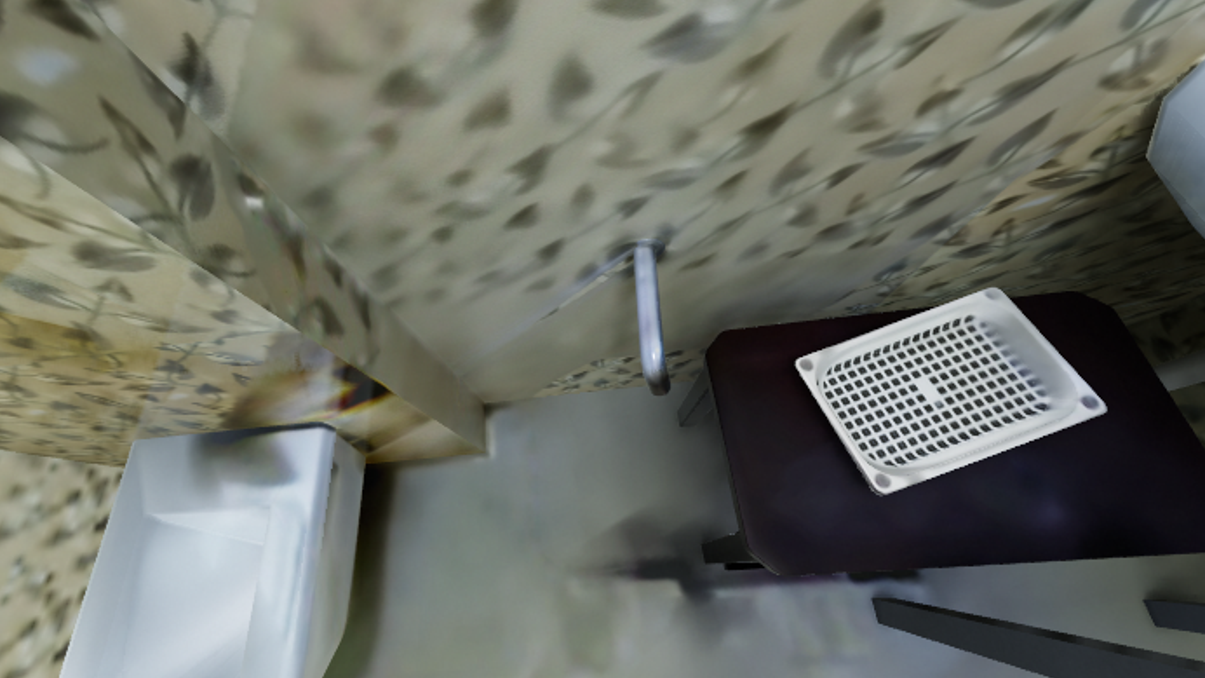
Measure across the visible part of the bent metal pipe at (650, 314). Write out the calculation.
True span ≈ 19.7 cm
Opposite edges: (648, 239), (654, 395)
Span in pixels = √((654 − 648)² + (395 − 239)²) = 156 px
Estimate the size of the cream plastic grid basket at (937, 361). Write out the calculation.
True span ≈ 27.8 cm
Opposite edges: (834, 429), (1053, 348)
Span in pixels = √((1053 − 834)² + (429 − 348)²) = 233 px
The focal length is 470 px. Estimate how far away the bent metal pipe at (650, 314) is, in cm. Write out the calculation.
Depth = focal length × true span ÷ span in pixels = 470 × 19.7 ÷ 156 = 59.4 cm
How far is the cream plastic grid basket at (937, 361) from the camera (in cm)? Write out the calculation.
Depth = focal length × true span ÷ span in pixels = 470 × 27.8 ÷ 233 = 56.1 cm
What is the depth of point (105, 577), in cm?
74.2
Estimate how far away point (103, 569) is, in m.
0.75
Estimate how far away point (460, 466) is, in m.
1.14
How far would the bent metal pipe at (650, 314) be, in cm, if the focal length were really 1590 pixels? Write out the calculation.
Depth = focal length × true span ÷ span in pixels = 1590 × 19.7 ÷ 156 = 200.8 cm
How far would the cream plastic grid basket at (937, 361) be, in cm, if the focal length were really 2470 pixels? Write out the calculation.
Depth = focal length × true span ÷ span in pixels = 2470 × 27.8 ÷ 233 = 294.7 cm
